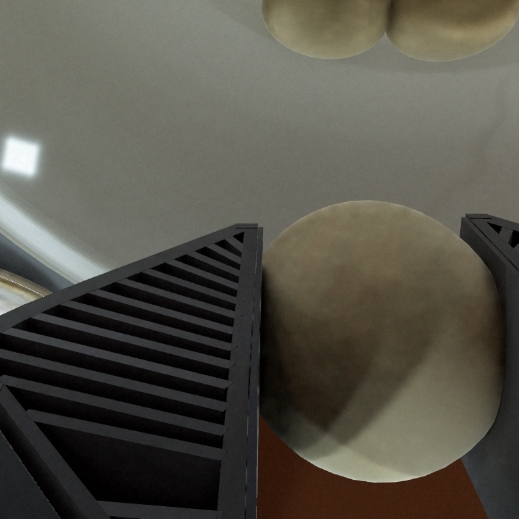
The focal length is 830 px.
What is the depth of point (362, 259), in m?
0.076
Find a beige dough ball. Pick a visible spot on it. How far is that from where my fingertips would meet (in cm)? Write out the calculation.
Where the fingertips would meet: pixel (356, 326), depth ≈ 9.9 cm
Beige dough ball: pixel (372, 284), depth ≈ 7.4 cm
Ahead = object depth - fingertip depth = 7.4 - 9.9 = -2.5 cm
Right of the fingertips ≈ -0.2 cm
Down from the fingertips ≈ -0.6 cm
Total distance = √(ahead² + right² + down²) = √((-2.5)² + (-0.2)² + (-0.6)²) = 2.6 cm
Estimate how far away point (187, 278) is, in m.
0.080
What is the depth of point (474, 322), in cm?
7.6
